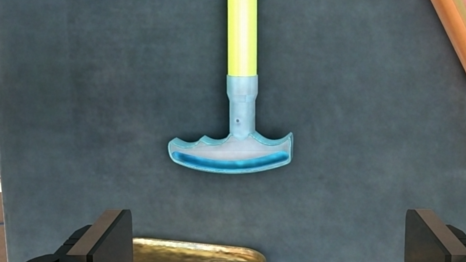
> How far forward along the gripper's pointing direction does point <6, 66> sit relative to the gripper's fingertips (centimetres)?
That'd be 16.7 cm.
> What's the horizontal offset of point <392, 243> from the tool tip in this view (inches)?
3.2 in right to line up with point <392, 243>.
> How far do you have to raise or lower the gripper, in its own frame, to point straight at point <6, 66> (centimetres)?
Go 4.2 cm up.
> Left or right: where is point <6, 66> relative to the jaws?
Going by the photo, left.
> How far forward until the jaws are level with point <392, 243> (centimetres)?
Still 16.7 cm.
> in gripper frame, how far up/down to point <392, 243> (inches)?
Shift 2.9 in down.
